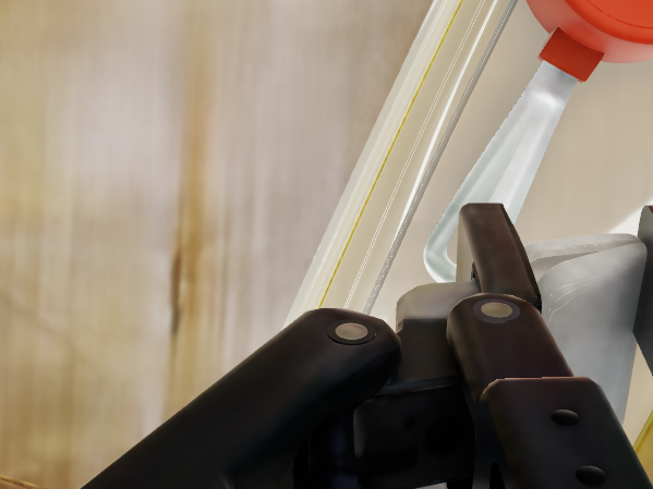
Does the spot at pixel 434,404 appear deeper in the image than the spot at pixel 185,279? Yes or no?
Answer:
no
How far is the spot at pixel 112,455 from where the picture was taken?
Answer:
approximately 11.7 inches
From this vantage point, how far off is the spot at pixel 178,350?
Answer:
approximately 11.6 inches
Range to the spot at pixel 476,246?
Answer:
approximately 5.8 inches
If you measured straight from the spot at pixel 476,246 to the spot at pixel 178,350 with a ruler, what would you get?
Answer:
approximately 6.5 inches
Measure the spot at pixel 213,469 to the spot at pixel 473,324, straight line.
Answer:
approximately 1.6 inches
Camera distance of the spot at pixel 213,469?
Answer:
approximately 3.7 inches
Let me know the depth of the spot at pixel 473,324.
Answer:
approximately 4.7 inches
